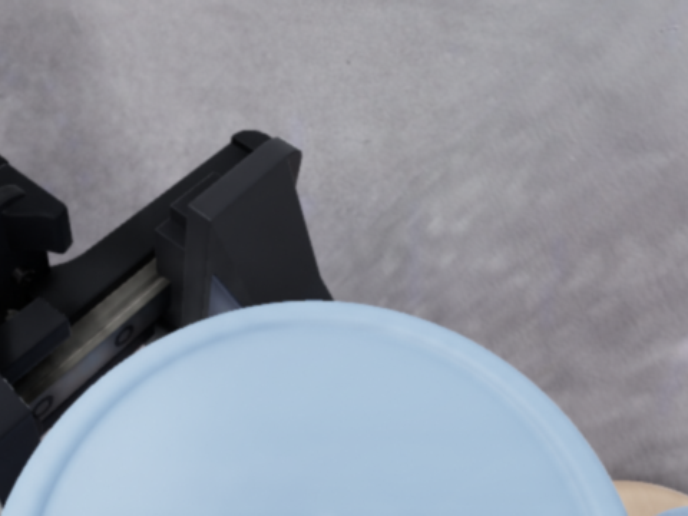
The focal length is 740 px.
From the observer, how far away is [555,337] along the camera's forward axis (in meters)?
0.42

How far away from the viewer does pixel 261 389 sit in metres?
0.07

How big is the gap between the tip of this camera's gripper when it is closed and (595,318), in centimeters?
37.5

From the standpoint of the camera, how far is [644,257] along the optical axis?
0.45m

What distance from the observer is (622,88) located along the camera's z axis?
0.52 meters

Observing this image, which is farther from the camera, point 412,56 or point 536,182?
point 412,56

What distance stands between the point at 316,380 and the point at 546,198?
41.7cm

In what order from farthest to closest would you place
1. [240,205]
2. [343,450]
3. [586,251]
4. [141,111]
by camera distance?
[141,111] > [586,251] > [240,205] > [343,450]

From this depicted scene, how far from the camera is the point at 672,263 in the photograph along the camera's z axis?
0.45 meters

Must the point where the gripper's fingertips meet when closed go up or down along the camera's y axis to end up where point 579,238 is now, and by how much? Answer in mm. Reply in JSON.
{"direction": "up", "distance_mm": 37}

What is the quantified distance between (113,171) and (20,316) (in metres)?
0.35

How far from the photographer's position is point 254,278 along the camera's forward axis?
0.13 meters

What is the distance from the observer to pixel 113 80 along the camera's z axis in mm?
490

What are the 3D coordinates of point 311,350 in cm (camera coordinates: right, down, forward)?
(-0.3, 1.0, 7.7)

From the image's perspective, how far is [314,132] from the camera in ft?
1.58

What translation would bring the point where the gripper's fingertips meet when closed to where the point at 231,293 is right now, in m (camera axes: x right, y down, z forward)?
(-0.018, -0.019, 0.050)

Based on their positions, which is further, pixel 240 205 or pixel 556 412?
pixel 240 205

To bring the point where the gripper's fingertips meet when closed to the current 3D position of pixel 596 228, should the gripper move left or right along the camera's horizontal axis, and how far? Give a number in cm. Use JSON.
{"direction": "right", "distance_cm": 15.8}

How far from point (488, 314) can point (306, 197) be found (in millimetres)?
130

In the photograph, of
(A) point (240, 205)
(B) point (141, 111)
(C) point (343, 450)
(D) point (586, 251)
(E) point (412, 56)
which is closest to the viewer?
(C) point (343, 450)

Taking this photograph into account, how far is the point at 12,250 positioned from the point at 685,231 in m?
0.43

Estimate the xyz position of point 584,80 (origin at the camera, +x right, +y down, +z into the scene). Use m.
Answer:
(0.169, -0.125, 0.524)

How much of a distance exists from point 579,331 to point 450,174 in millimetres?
126

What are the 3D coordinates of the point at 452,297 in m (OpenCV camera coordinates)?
(0.062, 0.023, 0.425)

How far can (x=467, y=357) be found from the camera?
0.252ft

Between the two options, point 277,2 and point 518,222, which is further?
point 277,2

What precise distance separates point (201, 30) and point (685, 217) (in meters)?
0.35
